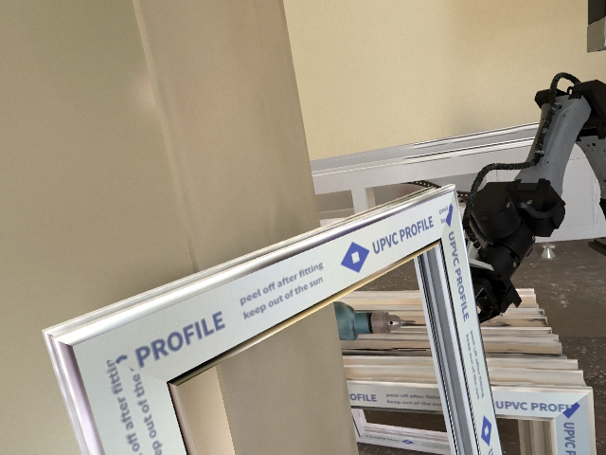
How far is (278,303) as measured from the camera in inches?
12.52

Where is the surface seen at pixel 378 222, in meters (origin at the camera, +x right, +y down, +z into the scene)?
(0.070, -0.005, 0.401)

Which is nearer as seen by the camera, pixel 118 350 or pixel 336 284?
pixel 118 350

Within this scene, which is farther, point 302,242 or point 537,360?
point 537,360

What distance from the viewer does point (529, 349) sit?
0.683 metres

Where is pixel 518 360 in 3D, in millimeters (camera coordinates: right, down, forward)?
(322, 199, 658)

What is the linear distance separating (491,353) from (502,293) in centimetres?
11.5

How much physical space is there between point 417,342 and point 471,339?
262 mm

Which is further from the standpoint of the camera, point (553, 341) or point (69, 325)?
point (553, 341)

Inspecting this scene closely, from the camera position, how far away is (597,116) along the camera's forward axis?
77.6 centimetres

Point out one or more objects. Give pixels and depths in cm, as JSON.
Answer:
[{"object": "green power drill", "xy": [380, 319], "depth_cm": 75.5}]

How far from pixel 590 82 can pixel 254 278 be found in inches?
28.18

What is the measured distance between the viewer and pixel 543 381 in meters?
0.604

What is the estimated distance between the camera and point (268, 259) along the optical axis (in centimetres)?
31.4

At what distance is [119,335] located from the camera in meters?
0.239

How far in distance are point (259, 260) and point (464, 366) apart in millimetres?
312

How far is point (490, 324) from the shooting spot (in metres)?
0.779

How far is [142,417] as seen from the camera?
0.246 metres
